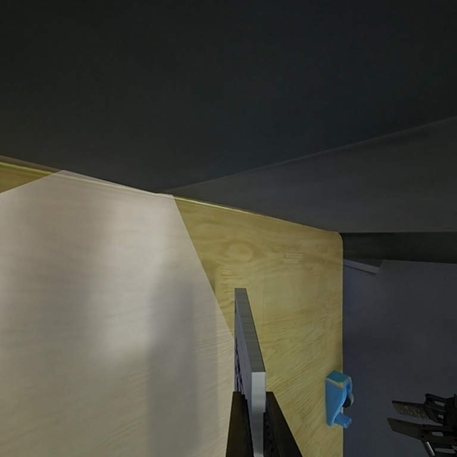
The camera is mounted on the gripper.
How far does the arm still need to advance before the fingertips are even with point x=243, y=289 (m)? Approximately 0.123 m.
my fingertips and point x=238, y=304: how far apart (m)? Approximately 0.088 m.
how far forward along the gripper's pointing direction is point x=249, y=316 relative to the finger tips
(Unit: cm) Approximately 5.2 cm.
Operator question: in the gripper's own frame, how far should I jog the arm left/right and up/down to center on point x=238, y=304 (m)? Left 0.005 m, up 0.042 m.
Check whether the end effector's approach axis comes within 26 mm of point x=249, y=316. No.
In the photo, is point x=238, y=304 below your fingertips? No.
